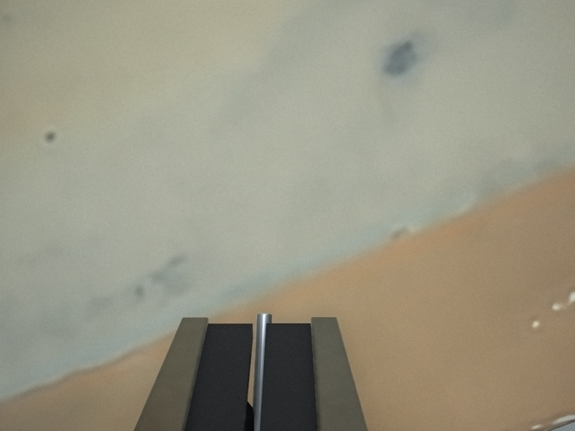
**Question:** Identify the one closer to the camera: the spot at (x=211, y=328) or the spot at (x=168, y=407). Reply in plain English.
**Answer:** Of the spot at (x=211, y=328) and the spot at (x=168, y=407), the shallower in depth is the spot at (x=168, y=407).

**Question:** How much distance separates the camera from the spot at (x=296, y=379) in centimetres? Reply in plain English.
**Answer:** In camera coordinates, the spot at (x=296, y=379) has a depth of 10.0 cm.

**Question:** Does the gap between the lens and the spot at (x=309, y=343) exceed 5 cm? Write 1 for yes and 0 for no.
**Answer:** 1

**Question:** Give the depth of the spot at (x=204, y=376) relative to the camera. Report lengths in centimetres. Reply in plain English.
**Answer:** The spot at (x=204, y=376) has a depth from the camera of 10.1 cm.

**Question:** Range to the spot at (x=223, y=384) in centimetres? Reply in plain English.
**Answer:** The spot at (x=223, y=384) is at a depth of 9.9 cm.

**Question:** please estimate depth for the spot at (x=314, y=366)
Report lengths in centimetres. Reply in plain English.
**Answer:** The spot at (x=314, y=366) appears at a camera distance of 10.3 cm.

